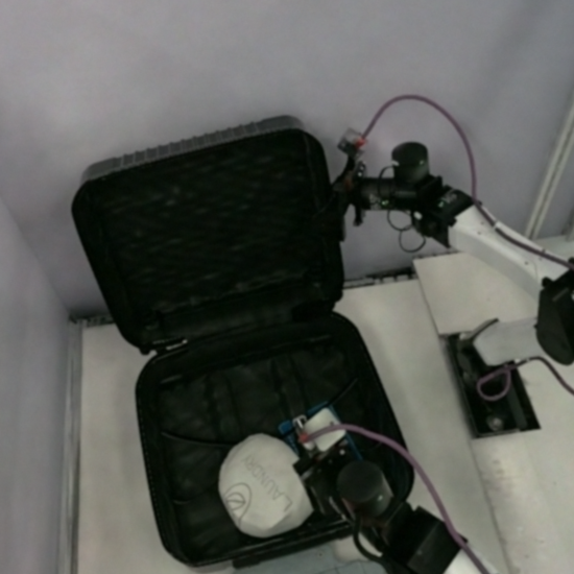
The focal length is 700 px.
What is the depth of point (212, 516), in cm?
121.5
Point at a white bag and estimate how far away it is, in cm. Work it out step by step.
Pixel: (255, 499)
Opposite edges: (249, 437), (275, 534)
Apparent size = sqrt((275 - 249)^2 + (534 - 437)^2) = 100 px
Actual size ≈ 16.2 cm
Depth = focal length * actual size / apparent size = 700 * 16.2 / 100 = 113.4 cm
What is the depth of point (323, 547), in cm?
115.6
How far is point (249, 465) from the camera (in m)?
1.160
